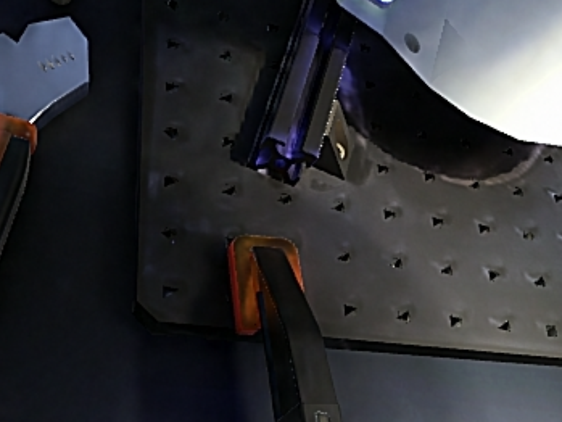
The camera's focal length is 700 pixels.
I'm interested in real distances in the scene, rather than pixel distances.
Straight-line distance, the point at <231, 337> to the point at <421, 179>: thirteen centimetres.
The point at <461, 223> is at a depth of thirty-four centimetres.
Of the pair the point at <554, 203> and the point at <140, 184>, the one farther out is the point at <554, 203>.
